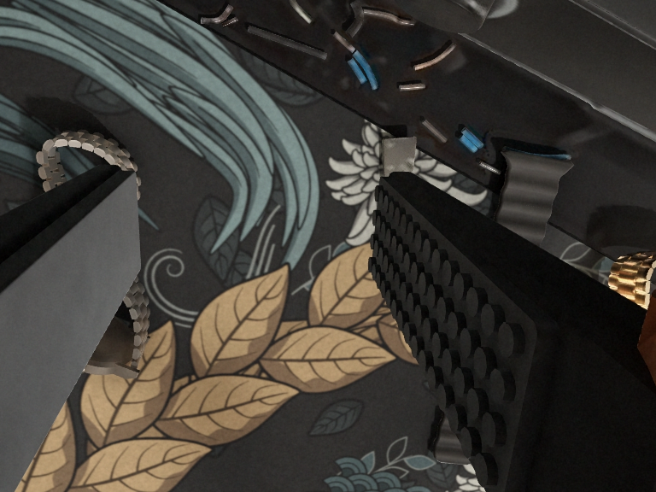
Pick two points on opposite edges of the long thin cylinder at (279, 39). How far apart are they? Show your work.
Real size ≈ 2.8 cm
Endpoints: (248, 28), (326, 56)
Size in the image = √((326 − 248)² + (56 − 28)²) = 83 px
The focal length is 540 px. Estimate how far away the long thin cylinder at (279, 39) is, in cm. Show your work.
Depth = focal length × real size / size in the image = 540 × 2.8 / 83 = 18.2 cm
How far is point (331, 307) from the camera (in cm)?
21.3
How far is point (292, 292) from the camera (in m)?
0.210
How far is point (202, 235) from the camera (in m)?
0.201
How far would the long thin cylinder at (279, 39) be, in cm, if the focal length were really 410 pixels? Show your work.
Depth = focal length × real size / size in the image = 410 × 2.8 / 83 = 13.8 cm
